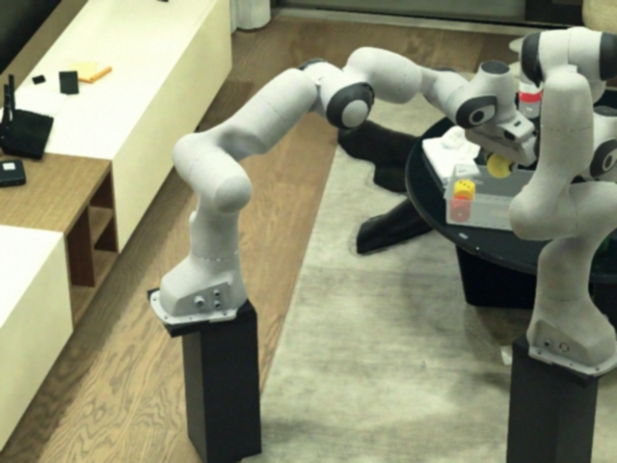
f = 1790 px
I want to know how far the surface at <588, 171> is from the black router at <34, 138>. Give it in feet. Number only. 5.1
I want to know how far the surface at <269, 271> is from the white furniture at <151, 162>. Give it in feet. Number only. 1.5
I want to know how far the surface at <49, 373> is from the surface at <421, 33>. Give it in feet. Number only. 7.3
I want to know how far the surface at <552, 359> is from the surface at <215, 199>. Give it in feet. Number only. 2.7
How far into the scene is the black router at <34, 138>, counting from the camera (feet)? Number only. 15.7
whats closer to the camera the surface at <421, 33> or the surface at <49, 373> surface at <49, 373>
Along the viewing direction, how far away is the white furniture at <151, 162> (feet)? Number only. 16.7
